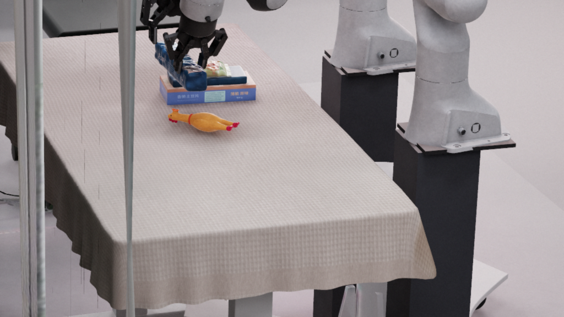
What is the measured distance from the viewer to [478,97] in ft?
14.082

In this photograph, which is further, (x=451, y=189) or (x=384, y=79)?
(x=384, y=79)

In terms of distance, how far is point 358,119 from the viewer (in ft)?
15.586

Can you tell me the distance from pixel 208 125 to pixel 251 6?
1.082 ft

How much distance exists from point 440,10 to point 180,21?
1.736 feet

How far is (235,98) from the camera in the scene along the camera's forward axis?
450.2 centimetres

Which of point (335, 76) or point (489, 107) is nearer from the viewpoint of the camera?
point (489, 107)

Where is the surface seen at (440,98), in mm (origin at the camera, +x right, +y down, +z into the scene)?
(329, -125, 4244)

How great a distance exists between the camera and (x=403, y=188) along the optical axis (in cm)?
435.9

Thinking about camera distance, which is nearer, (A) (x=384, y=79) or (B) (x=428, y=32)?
(B) (x=428, y=32)

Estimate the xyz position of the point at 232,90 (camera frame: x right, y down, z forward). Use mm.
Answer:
(-108, -149, 4493)

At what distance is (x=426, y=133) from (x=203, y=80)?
47.6 centimetres

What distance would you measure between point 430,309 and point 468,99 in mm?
471

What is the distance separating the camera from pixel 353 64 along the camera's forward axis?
470.9 cm

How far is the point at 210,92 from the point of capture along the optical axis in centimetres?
448.3

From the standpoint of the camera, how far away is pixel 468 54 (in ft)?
13.931

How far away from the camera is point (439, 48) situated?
13.806ft
